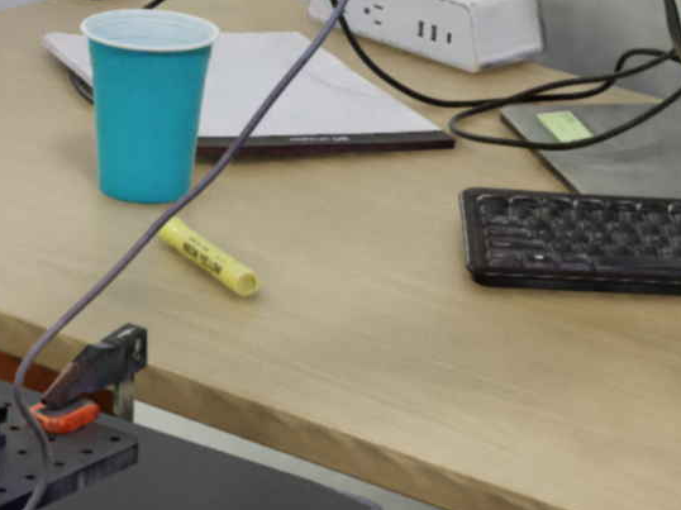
Guess how far the yellow marker @ <194, 242> is from the lens. Answer in a sentence.
=> The camera is separated from the yellow marker @ <194, 242> by 2.84 metres.
Find the real distance, not the image one, between the black keyboard @ <670, 262> and the teal cup @ <174, 63>. Answer in a sentence.
=> The black keyboard @ <670, 262> and the teal cup @ <174, 63> are 0.37 metres apart.
Measure the straight-line distance from the point at <249, 268> to the white power strip @ <403, 3>. Answer in a sentence.
=> The distance separating the point at <249, 268> and the white power strip @ <403, 3> is roughly 0.55 metres.
Camera distance of the black cable @ <486, 105>? Answer in a sentence.
=> The distance between the camera and the black cable @ <486, 105> comes out to 3.22 metres.
distance camera the white power strip @ <403, 3>
Answer in a sentence.
=> From where the picture was taken, the white power strip @ <403, 3> is about 3.34 metres away.
Please report the distance between the lens and the black keyboard @ <670, 262>. Answer in a sentence.
=> The camera is separated from the black keyboard @ <670, 262> by 2.85 metres.
Range to the teal cup @ <174, 63>? Answer in a sentence.
=> The distance between the camera and the teal cup @ <174, 63> comes out to 2.92 metres.
What distance separates the yellow marker @ <194, 242> from the point at <249, 201>? Answer in a sentence.
=> Going straight from the yellow marker @ <194, 242> to the point at <249, 201> covers 0.15 metres.
